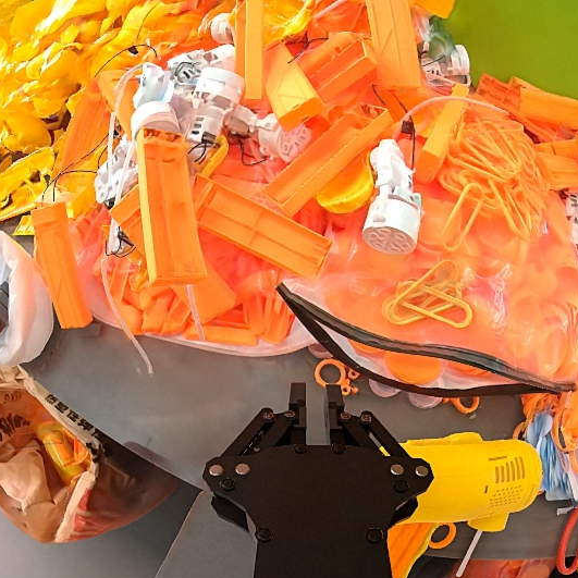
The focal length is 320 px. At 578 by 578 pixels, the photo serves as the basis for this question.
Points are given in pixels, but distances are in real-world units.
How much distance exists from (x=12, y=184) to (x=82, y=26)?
0.262 metres

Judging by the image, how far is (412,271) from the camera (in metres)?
0.214

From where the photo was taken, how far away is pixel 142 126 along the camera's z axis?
0.576 feet

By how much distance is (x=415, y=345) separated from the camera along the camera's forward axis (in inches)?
7.26

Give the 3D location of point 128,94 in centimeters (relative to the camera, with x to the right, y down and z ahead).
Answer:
(-13.2, -16.1, 20.3)

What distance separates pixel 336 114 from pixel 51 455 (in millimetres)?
829

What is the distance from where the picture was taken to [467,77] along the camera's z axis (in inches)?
9.28

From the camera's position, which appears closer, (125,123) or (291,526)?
(291,526)

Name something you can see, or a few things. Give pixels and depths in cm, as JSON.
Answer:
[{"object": "loop clips", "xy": [402, 299], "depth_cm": 19.4}, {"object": "orange plastic ring", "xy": [349, 385], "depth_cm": 23.6}, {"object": "yellow plastic toy", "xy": [25, 197], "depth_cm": 34.0}, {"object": "white plastic fitting", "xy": [186, 59], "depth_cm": 21.0}]

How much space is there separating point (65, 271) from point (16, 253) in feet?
0.236

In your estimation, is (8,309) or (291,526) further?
(8,309)

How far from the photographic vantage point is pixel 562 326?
7.25 inches

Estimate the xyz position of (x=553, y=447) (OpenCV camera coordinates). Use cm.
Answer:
(23.3, 14.0, 18.5)

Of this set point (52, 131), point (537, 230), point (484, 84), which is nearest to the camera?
point (537, 230)

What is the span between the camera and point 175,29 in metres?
0.245

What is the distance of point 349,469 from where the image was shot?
0.108 metres

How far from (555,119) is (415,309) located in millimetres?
283

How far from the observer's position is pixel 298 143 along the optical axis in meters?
0.222
